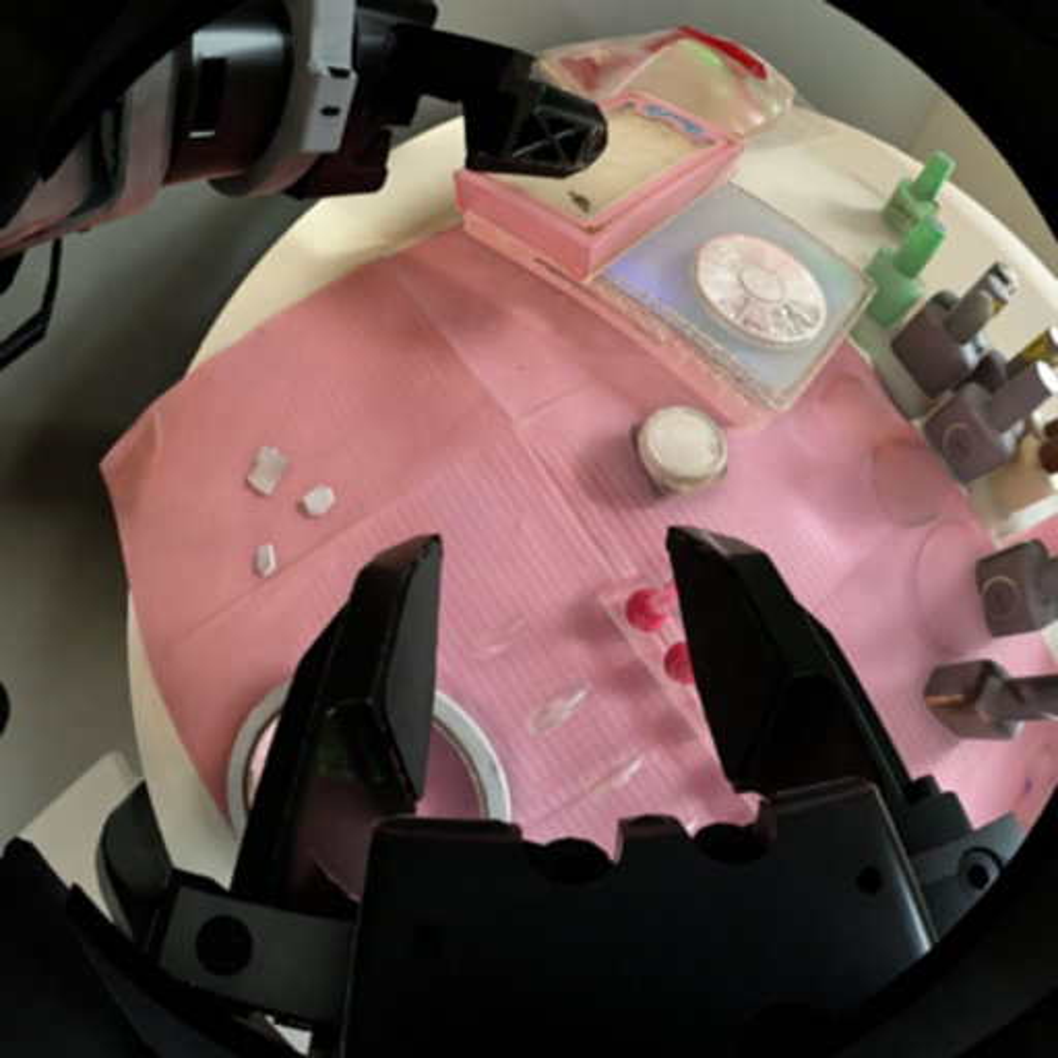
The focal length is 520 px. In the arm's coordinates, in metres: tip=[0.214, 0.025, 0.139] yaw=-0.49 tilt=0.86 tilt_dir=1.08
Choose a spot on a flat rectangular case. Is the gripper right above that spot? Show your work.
Flat rectangular case: at (660, 313)
Spot straight below the gripper: (545, 596)
Error right in the picture: about 0.047 m
Error up in the picture: about 0.102 m
Picture right, in the arm's axes = (cos(yaw), sin(yaw)) = (cos(-0.49), sin(-0.49)) = (0.882, -0.471)
Picture up, in the arm's axes = (-sin(yaw), cos(yaw)) = (0.471, 0.882)
Move = error right * picture right + error up * picture up = 0.047 * (0.882, -0.471) + 0.102 * (0.471, 0.882) = (0.089, 0.068) m
New position = tip + move = (0.214, 0.025) + (0.089, 0.068) = (0.303, 0.093) m
Distance to move = sqrt(0.089^2 + 0.068^2) = 0.112 m
Lined up (within 0.02 m)? 0.112 >= 0.02, so no
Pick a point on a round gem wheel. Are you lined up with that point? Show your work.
Round gem wheel: at (790, 304)
Spot straight below the gripper: (545, 596)
Error right in the picture: about 0.099 m
Error up in the picture: about 0.104 m
Picture right, in the arm's axes = (cos(yaw), sin(yaw)) = (cos(-0.49), sin(-0.49)) = (0.882, -0.471)
Picture up, in the arm's axes = (-sin(yaw), cos(yaw)) = (0.471, 0.882)
Move = error right * picture right + error up * picture up = 0.099 * (0.882, -0.471) + 0.104 * (0.471, 0.882) = (0.136, 0.045) m
New position = tip + move = (0.214, 0.025) + (0.136, 0.045) = (0.350, 0.070) m
Distance to move = sqrt(0.136^2 + 0.045^2) = 0.143 m
Lined up (within 0.02 m)? 0.143 >= 0.02, so no
